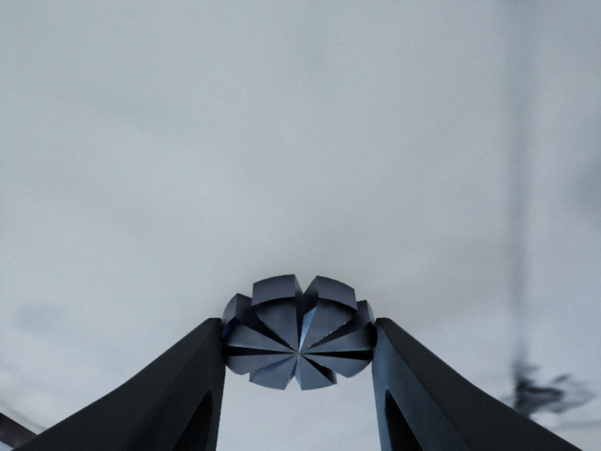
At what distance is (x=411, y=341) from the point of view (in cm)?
7.5

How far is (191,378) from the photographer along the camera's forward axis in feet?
0.22

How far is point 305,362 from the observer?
92 mm

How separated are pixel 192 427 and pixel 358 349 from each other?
0.118 ft

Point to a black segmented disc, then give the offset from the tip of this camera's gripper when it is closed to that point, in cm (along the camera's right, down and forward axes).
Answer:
[329,344], offset (0.6, -0.1, -0.6)

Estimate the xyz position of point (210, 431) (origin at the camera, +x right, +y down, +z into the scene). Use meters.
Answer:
(-0.017, 0.039, 0.080)

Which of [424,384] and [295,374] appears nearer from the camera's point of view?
[424,384]

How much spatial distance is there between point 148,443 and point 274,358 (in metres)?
0.04

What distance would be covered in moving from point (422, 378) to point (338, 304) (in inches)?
0.95

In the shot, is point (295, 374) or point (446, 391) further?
point (295, 374)

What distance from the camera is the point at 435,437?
0.179 ft

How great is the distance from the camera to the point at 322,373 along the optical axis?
0.10m

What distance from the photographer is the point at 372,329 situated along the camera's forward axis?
8.7cm

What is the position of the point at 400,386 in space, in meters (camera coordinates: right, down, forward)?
(0.016, 0.026, 0.070)

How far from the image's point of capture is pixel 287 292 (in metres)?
0.08

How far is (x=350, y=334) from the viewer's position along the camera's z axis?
8.6 centimetres

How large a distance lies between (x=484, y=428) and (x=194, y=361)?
4.3cm

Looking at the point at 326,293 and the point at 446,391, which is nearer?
the point at 446,391
